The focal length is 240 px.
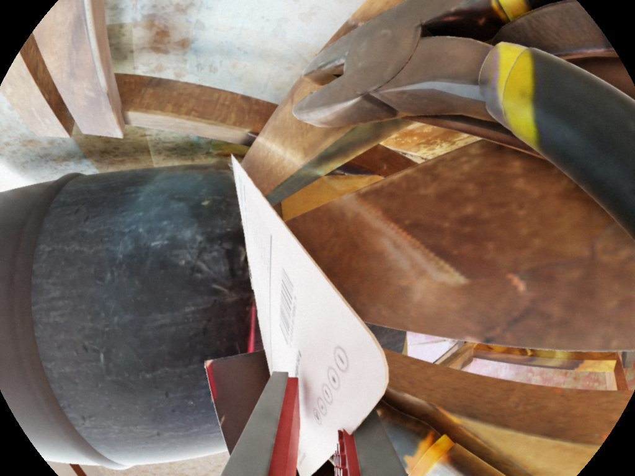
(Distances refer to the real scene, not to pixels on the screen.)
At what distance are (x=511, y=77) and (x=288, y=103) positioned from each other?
0.452ft

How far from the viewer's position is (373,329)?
33.0cm

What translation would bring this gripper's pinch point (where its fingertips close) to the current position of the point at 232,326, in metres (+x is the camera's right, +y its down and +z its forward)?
(-0.090, 0.043, 0.174)

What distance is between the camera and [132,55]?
0.169 meters

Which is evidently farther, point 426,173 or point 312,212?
point 312,212

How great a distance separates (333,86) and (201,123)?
0.580 ft

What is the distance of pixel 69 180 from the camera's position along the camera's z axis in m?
0.236

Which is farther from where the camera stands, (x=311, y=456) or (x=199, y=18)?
(x=199, y=18)

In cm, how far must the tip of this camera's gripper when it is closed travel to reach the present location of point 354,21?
14.7

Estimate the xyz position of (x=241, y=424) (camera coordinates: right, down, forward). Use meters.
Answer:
(-0.042, 0.103, 0.101)

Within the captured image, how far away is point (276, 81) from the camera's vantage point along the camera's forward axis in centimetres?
30.3

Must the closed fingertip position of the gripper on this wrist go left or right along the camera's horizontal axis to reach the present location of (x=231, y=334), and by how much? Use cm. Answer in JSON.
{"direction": "left", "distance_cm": 9.1}

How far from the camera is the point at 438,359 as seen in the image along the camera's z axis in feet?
1.626

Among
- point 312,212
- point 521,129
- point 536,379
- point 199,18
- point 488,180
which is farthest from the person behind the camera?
point 536,379

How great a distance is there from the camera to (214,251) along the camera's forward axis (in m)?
0.255

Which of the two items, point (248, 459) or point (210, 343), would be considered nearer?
point (248, 459)

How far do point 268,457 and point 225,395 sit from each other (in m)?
0.113

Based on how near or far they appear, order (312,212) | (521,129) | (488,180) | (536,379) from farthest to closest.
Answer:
(536,379) > (312,212) > (488,180) > (521,129)

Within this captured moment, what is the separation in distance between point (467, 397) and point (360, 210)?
0.082m

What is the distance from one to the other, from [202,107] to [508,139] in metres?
0.234

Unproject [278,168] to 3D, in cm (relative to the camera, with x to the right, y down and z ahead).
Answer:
(-2.6, -4.6, 15.5)

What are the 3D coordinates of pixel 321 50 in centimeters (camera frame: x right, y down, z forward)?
(0.2, -9.6, 9.8)

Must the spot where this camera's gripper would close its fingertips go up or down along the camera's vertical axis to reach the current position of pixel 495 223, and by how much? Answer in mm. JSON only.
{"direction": "up", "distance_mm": 55}

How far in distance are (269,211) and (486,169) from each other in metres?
0.067

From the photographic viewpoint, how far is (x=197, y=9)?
0.477 ft

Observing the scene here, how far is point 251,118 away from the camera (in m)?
0.211

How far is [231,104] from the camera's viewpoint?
0.661ft
